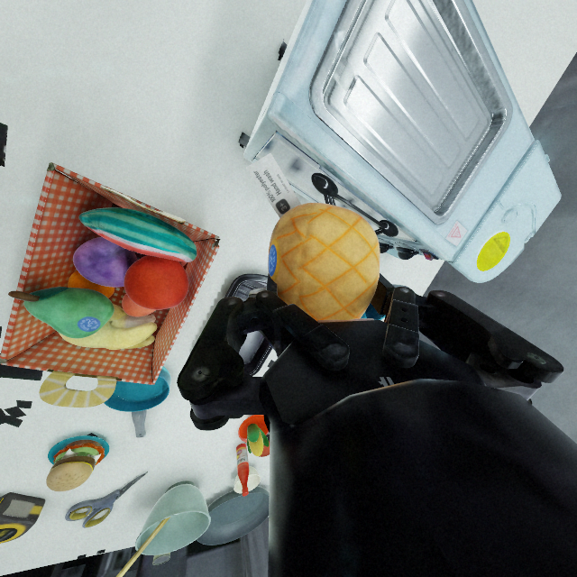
Question: Estimate how far the green plush fruit located at 77,305 lies from the plush pineapple located at 332,261 in the physical scene.
Answer: approximately 32.3cm

Question: Estimate the camera's range to the red plush fruit located at 165,278.
Answer: approximately 26.8cm

Question: Work out how much farther the light blue toaster oven located at 486,228 lies from the camera than the ridged silver metal panel located at 426,140 does.
Answer: approximately 6.7cm

Question: Tell me the distance from the viewpoint to the plush watermelon slice located at 138,233.
Answer: approximately 24.2cm

Question: is the light green bowl located at 179,526 closer than 30cm to the camera
True or false?
Answer: false

Question: Distance of the green plush fruit located at 77,305 from the lens?
Answer: approximately 25.2cm

Question: is the plush pineapple located at 332,261 further away than 20cm from cam
True or false?
Answer: false

